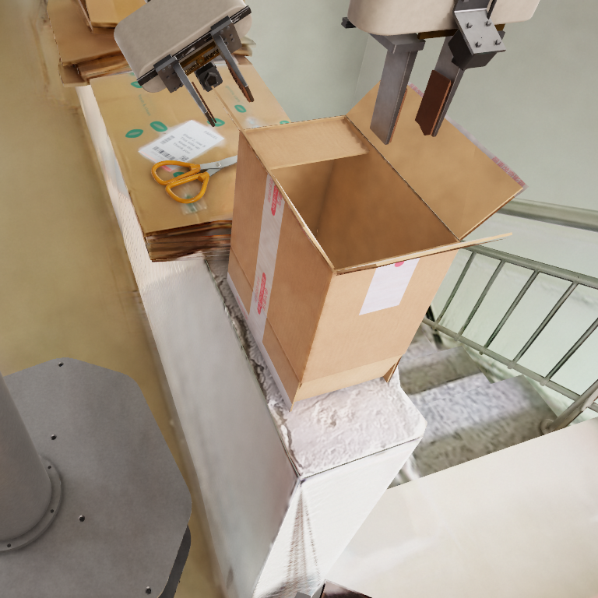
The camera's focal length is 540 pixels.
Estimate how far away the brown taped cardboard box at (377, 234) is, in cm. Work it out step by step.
Real size: about 36.1 cm
Edges: (366, 94), (389, 381)
Size in the image = sqrt((389 - 366)^2 + (381 - 94)^2) = 288 px
Distance = focal length * real size / size in the image = 540 * 36.1 / 288 = 67.7 cm
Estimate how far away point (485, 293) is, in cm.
198.4
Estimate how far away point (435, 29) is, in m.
0.378
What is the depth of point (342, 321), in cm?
55.2
